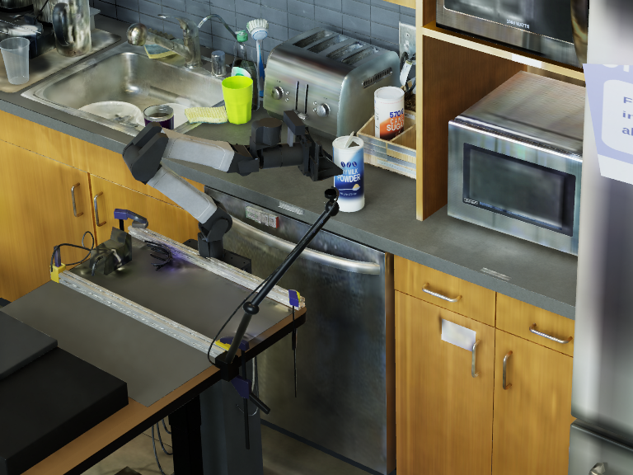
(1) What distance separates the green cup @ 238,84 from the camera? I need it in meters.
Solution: Its depth is about 4.84 metres.
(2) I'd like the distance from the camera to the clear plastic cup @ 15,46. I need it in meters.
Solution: Estimated at 5.09 metres.
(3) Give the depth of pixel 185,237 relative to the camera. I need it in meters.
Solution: It's 4.79 metres away.
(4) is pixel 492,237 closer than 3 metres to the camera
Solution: No.
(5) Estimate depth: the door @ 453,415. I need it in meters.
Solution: Maybe 4.42 metres.
